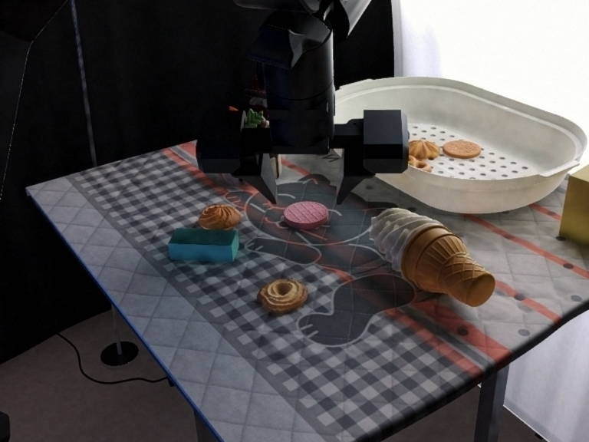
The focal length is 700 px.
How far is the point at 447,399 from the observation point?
19.21 inches

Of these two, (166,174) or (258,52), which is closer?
(258,52)

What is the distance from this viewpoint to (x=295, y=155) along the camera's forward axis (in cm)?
83.4

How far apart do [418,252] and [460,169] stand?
0.244 m

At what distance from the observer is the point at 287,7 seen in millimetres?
496

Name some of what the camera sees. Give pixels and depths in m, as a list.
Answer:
- pink round cookie (318,214): 0.695 m
- flat round brown cookie (465,150): 0.806 m
- ring shaped brown cookie (284,297): 0.574 m
- swirled round brown cookie (222,214): 0.689 m
- ice cream cone (421,252): 0.559 m
- teal block (197,240): 0.638 m

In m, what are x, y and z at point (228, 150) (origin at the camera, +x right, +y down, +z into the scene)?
(-0.058, -0.062, 0.612)

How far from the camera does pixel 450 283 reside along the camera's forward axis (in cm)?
54.3

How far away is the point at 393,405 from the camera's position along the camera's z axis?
47.7 cm

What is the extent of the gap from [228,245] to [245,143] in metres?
0.093

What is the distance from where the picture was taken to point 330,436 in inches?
17.92

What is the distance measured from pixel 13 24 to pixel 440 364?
0.367 m

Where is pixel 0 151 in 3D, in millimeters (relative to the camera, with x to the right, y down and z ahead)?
(-122, -29, 290)

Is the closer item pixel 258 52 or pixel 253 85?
pixel 258 52

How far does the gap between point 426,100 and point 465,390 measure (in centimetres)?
49.4

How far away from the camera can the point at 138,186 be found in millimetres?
777

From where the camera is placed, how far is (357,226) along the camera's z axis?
685 mm

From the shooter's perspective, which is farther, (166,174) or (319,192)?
(166,174)
